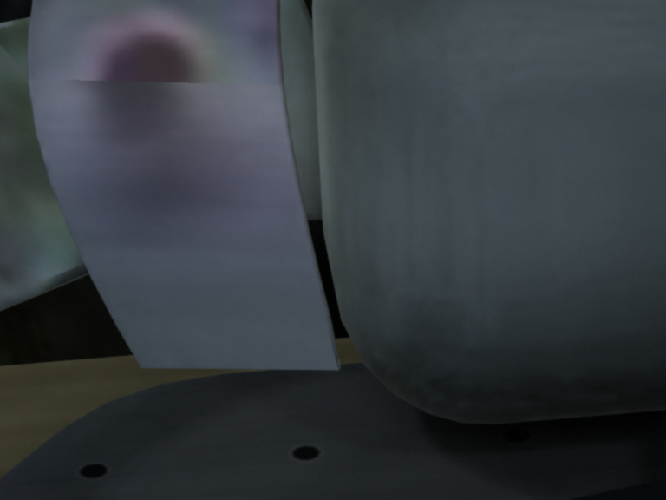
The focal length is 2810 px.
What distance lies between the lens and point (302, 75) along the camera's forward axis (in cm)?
55.3

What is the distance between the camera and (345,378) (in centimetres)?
54.9

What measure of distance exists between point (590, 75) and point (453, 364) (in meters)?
0.060

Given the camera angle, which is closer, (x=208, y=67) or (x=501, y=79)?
(x=208, y=67)

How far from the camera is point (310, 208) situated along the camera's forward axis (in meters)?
0.549

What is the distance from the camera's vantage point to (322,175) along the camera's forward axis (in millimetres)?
533

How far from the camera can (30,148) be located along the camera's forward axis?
540 millimetres

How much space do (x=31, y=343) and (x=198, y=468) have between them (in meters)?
1.163

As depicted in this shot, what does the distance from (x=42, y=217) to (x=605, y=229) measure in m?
0.111

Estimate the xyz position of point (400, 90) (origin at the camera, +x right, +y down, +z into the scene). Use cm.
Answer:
(1.2, -2.7, 48.2)

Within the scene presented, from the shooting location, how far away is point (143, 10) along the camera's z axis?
0.347 m

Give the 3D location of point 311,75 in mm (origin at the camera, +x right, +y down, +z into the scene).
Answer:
(-4, -34, 553)

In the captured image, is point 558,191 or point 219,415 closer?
point 558,191

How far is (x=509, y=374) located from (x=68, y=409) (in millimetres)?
109

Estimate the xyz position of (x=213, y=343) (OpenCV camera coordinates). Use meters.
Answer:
(-0.015, 0.012, 0.363)

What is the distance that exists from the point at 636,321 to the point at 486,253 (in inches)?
1.21

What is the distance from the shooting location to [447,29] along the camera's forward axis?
1.564 feet

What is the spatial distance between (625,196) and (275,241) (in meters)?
0.155

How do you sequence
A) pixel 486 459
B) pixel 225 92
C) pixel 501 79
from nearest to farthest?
pixel 225 92, pixel 501 79, pixel 486 459

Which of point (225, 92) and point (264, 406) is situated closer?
point (225, 92)

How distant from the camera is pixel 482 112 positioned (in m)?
0.479

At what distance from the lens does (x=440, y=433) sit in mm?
529

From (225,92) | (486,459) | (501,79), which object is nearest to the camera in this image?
(225,92)
